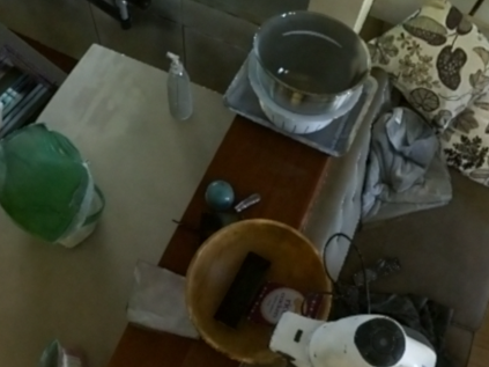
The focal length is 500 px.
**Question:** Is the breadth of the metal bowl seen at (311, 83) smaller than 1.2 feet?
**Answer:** Yep.

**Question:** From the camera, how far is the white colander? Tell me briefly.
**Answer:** Around 3.7 feet.

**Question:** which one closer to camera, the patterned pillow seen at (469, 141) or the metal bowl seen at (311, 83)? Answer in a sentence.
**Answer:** That's the metal bowl.

